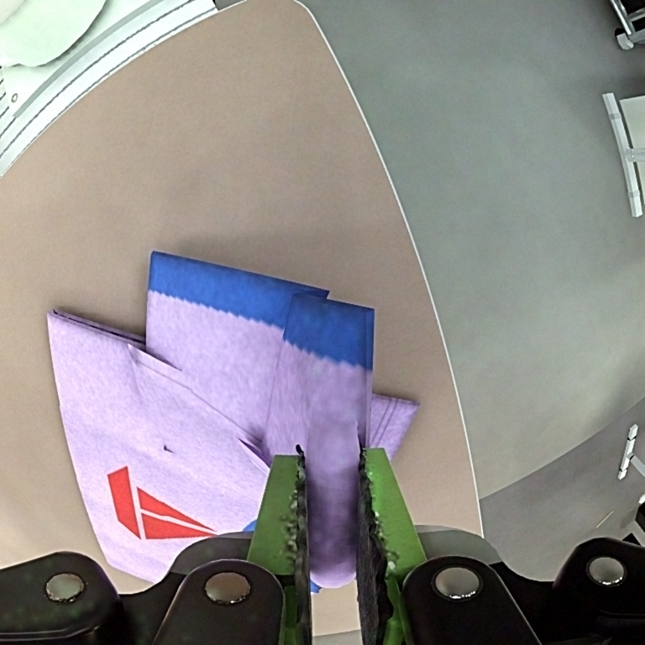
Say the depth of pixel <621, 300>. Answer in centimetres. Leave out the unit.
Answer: 109.1
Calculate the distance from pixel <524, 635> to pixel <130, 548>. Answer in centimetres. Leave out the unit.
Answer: 34.1
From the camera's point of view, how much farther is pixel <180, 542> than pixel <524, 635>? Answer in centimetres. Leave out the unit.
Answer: 20.0
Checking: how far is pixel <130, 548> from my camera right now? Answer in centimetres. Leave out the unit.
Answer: 22.5
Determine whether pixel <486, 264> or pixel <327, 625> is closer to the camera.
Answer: pixel <327, 625>
